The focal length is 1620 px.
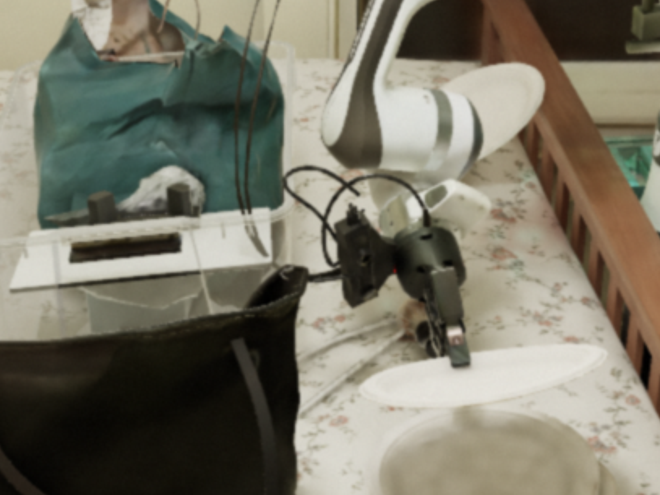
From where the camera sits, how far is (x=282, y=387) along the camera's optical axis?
1631 mm

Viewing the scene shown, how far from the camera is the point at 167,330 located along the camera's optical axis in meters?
1.532

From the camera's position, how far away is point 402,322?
2060 millimetres

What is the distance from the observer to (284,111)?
2135mm

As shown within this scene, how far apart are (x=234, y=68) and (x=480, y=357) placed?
513 millimetres

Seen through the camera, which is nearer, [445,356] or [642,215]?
[445,356]

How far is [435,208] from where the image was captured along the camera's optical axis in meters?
1.822

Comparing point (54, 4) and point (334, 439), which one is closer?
point (334, 439)

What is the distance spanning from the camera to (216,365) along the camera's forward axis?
1568 millimetres

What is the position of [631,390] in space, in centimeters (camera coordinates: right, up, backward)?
(36.5, -17.3, -195.7)

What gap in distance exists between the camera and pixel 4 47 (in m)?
2.923

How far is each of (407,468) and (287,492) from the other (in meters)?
0.152

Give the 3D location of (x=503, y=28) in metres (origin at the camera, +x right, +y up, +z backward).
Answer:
(0.279, 0.353, -2.615)

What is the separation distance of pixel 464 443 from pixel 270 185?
48.3 cm

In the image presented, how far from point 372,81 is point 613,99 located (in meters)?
1.338

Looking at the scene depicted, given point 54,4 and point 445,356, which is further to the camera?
point 54,4

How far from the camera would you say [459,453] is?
1798 mm

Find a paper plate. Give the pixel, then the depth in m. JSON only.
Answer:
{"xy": [550, 369], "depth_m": 1.658}
